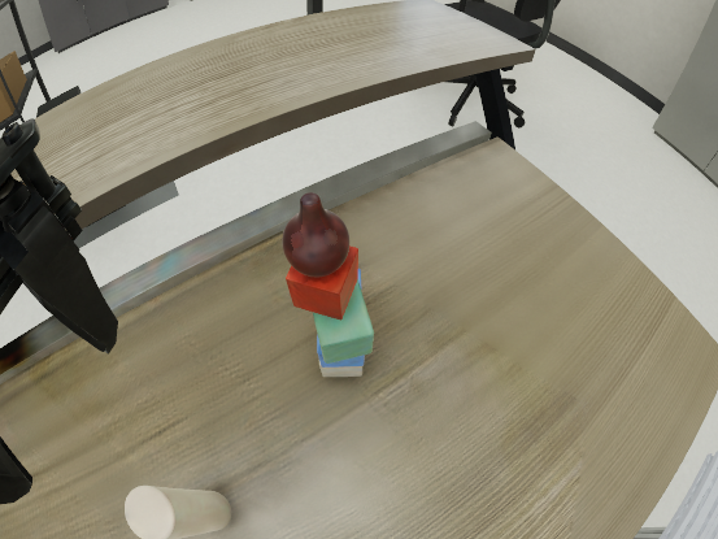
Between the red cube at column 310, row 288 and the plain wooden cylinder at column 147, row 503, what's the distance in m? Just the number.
0.138
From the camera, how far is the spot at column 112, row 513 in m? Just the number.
0.197
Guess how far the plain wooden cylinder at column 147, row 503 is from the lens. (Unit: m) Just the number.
0.137
